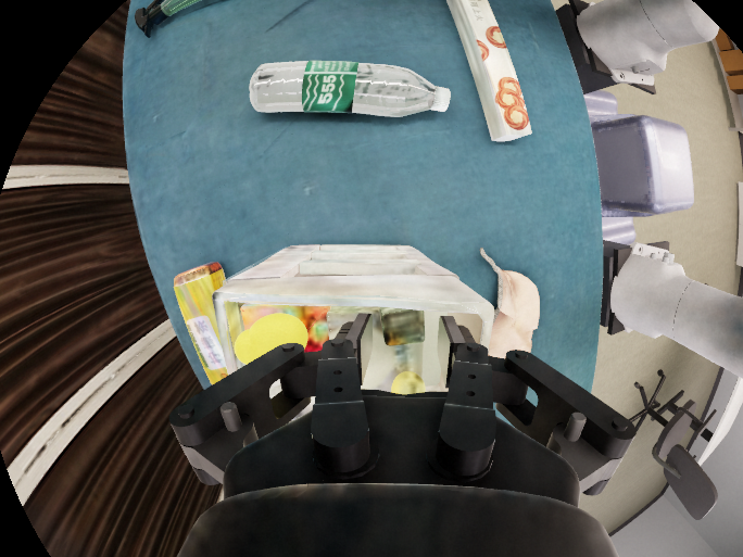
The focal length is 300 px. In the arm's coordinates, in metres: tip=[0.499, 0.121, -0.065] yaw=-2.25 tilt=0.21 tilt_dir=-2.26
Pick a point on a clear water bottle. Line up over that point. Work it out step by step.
Clear water bottle: pixel (341, 90)
Going straight down, the gripper lands at: (402, 331)
Gap right in the picture ~ -0.037 m
Gap up in the picture ~ 0.196 m
Picture right, in the arm's axes = (cos(yaw), sin(yaw)) = (cos(-2.25), sin(-2.25)) = (-0.628, -0.778)
Picture up, in the arm's axes = (-sin(yaw), cos(yaw)) = (0.778, -0.628)
Move = gap right * picture right + gap up * picture up = -0.037 * (-0.628, -0.778) + 0.196 * (0.778, -0.628) = (0.176, -0.094) m
Target = tip + move = (0.499, 0.121) + (0.176, -0.094) = (0.675, 0.027) m
Distance to move = sqrt(0.176**2 + (-0.094)**2) = 0.200 m
Already lined up (within 0.02 m)? 0.200 >= 0.02, so no
